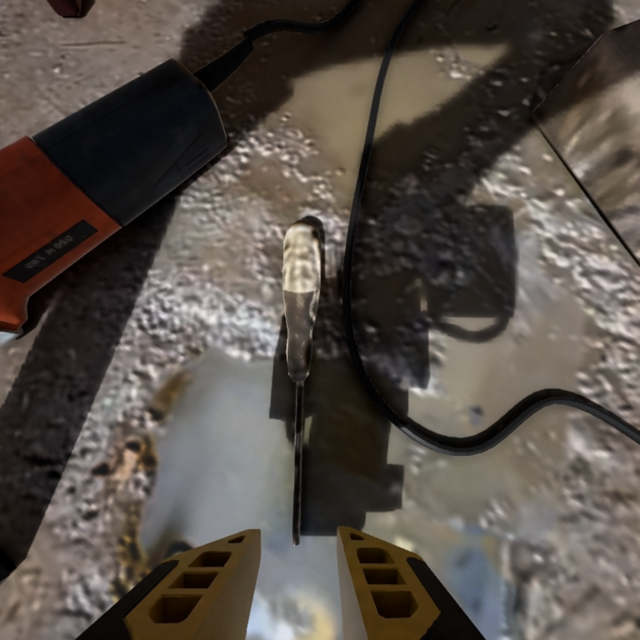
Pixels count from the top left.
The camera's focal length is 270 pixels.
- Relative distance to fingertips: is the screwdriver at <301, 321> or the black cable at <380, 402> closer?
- the black cable
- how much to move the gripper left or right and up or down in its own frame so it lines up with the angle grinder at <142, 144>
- left 10.0 centimetres, up 20.0 centimetres
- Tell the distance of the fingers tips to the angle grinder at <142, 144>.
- 23.1 centimetres
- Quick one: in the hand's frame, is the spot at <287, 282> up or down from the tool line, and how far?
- up 11.8 centimetres
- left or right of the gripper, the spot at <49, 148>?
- left
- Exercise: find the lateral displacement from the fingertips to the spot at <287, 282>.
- left 1.3 centimetres
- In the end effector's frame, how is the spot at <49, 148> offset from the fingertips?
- left 14.3 centimetres, up 19.0 centimetres, forward 4.3 centimetres
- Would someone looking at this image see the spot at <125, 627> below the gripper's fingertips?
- yes
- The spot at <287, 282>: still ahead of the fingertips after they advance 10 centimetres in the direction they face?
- no
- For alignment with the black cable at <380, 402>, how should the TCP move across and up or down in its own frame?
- right 4.8 centimetres, up 3.9 centimetres
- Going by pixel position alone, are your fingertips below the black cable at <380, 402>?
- yes
